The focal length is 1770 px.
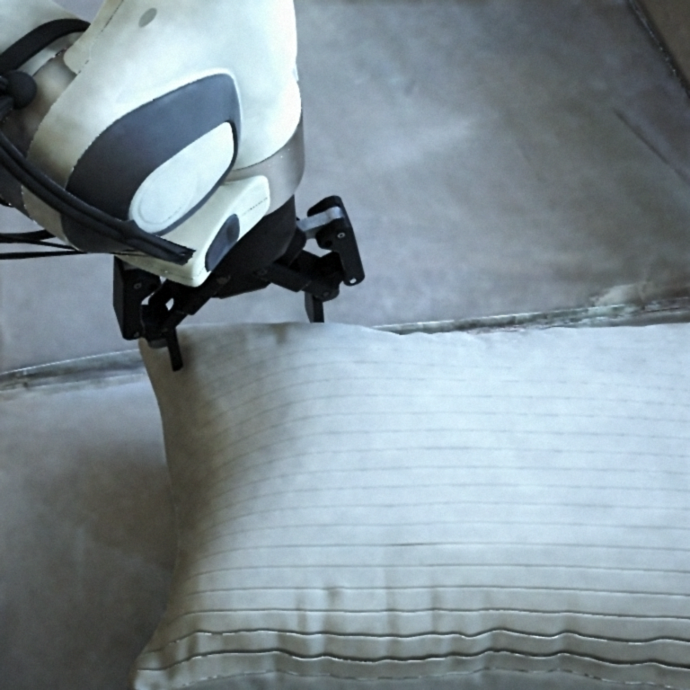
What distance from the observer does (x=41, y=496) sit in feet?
3.85

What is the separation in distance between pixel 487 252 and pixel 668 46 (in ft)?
0.86

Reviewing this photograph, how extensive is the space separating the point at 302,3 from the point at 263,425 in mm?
537

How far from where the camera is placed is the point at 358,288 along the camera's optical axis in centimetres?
130.9

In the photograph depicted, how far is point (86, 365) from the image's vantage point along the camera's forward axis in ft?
4.09

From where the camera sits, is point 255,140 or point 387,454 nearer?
point 255,140

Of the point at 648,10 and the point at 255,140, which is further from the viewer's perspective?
the point at 648,10

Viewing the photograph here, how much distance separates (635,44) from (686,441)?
1.859ft

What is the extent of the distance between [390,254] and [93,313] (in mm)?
227

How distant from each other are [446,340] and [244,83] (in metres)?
0.28

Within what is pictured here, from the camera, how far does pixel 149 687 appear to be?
3.190 ft

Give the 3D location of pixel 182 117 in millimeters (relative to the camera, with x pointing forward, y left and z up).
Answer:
(836, 77, 108)

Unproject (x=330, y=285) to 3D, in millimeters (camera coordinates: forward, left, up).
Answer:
(1088, 9, 37)

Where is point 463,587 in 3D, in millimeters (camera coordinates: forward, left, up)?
(982, -66, -134)

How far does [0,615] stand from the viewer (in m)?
1.13

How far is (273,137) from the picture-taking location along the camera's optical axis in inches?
36.39

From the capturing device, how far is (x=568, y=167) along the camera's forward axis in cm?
140.8

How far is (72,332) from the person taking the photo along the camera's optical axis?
1256 millimetres

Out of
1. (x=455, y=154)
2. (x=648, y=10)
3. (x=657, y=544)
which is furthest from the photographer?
(x=648, y=10)

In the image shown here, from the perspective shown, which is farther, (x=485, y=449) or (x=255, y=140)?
(x=485, y=449)

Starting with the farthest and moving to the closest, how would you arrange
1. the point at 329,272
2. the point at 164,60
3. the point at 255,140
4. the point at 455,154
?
1. the point at 455,154
2. the point at 329,272
3. the point at 255,140
4. the point at 164,60

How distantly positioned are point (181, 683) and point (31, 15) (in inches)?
14.47

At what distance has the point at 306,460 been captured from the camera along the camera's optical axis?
1.02 meters
